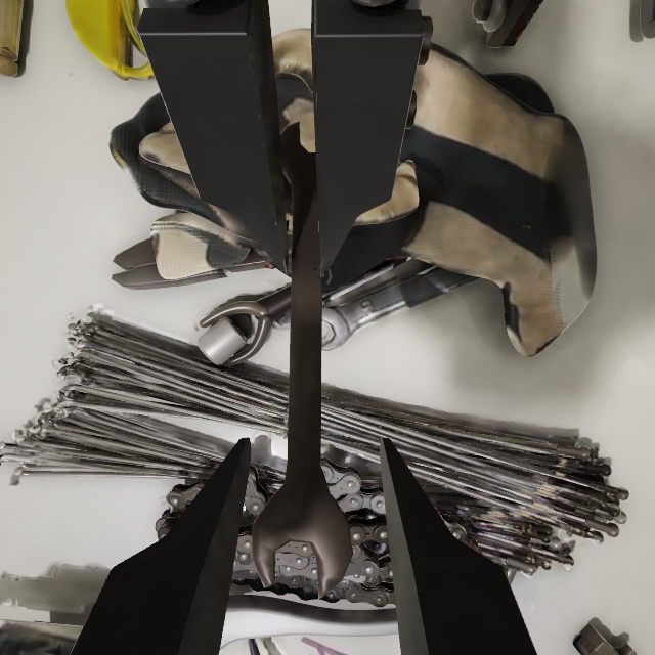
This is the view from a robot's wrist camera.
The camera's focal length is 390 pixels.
1. how far away is the dark open end wrench near (x=291, y=509) from the camera in this shot
(Unit: inches) Return JSON.
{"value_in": 3.5}
2. Quick sanity check: the silver wrench near (x=364, y=313) more than 15 inches out from the camera? Return JSON.
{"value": false}
3. How far is pixel (x=10, y=245) from me, looking through this camera? (Unit: inches) Return JSON.
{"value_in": 8.1}
4. please estimate depth for pixel (x=513, y=264)
(Unit: inches) Return JSON.
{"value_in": 6.7}
